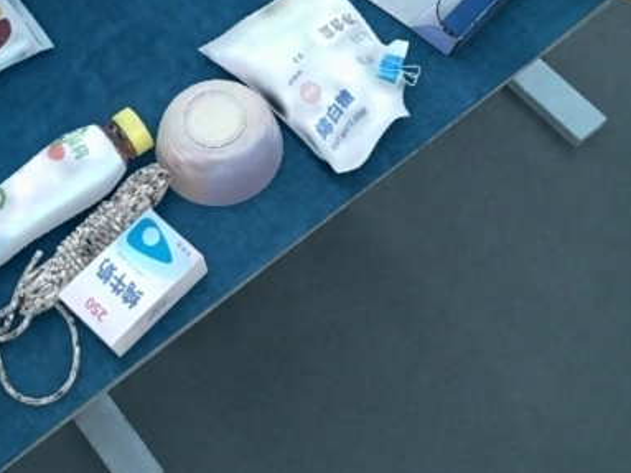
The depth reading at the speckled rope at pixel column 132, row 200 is 0.709 meters.
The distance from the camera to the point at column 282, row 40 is 0.763 meters.
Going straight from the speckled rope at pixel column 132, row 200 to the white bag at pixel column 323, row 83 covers 0.195 meters.
